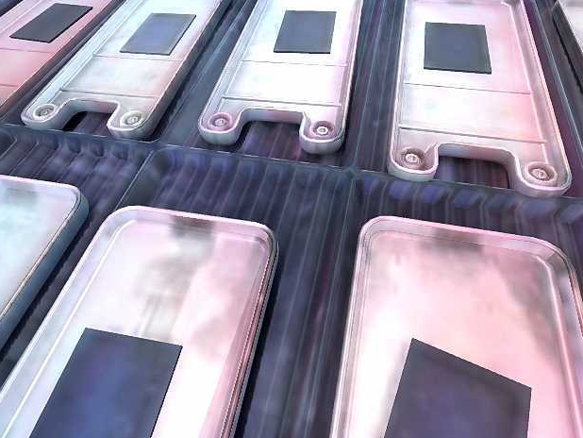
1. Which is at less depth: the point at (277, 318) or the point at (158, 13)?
point at (277, 318)
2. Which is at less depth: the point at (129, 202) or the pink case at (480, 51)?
point at (129, 202)
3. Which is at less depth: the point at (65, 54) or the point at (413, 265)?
point at (413, 265)
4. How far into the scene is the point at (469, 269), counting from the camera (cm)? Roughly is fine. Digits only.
8
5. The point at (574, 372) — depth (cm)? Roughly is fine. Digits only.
6
